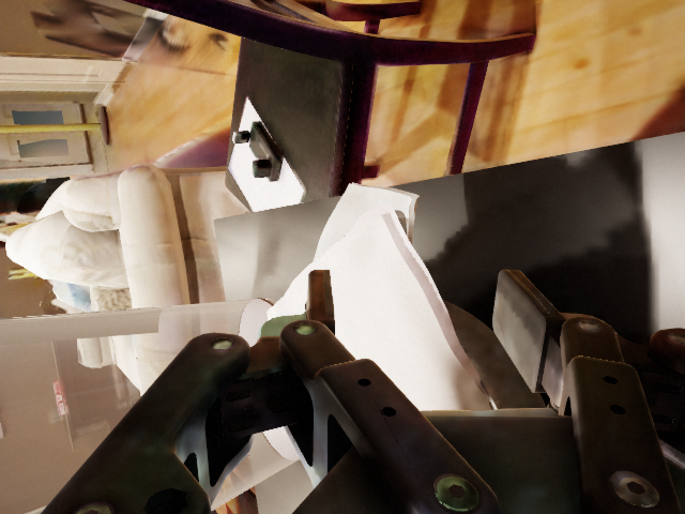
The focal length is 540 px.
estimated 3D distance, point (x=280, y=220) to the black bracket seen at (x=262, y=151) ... 693 millimetres
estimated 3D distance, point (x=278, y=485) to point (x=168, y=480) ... 538 millimetres
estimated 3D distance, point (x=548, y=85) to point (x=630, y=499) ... 1130 millimetres
